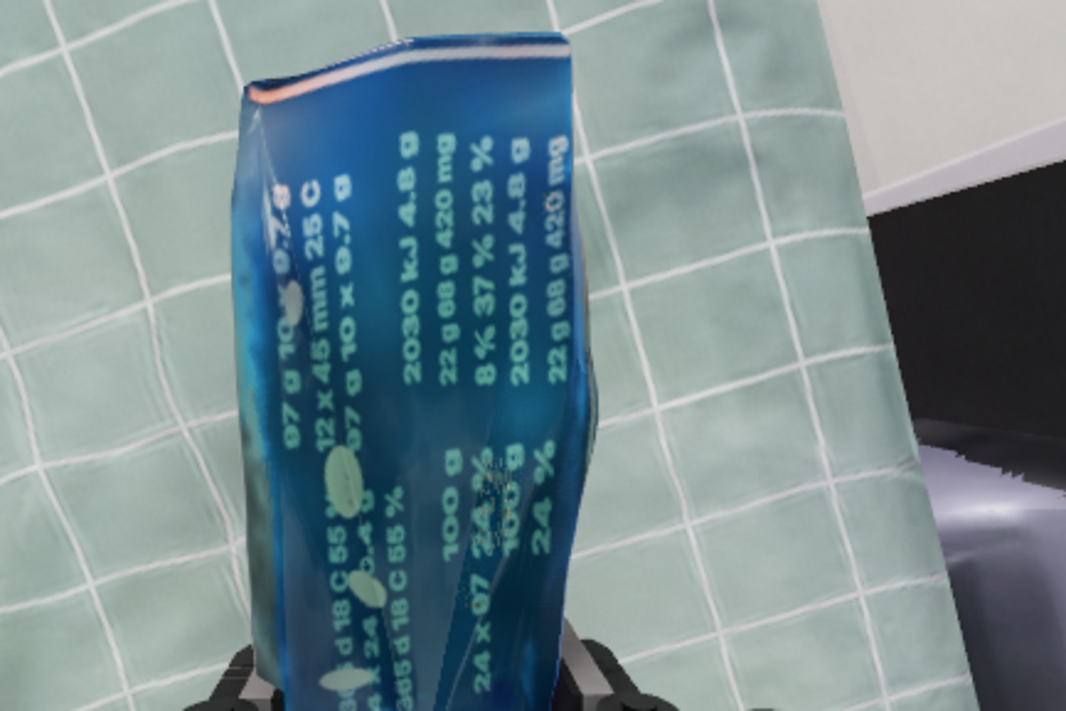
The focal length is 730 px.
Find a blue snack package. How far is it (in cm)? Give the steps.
Position in the image: (436, 303)
Edge pixels: (241, 460), (595, 437)
Apparent size = √((595 − 241)² + (460 − 437)²) = 355 px
Actual size ≈ 5.3 cm
Distance from the camera = focal length × actual size / apparent size = 730 × 5.3 / 355 = 10.9 cm
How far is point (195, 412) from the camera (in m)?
0.226
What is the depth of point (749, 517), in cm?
23.6
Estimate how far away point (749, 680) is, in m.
0.242
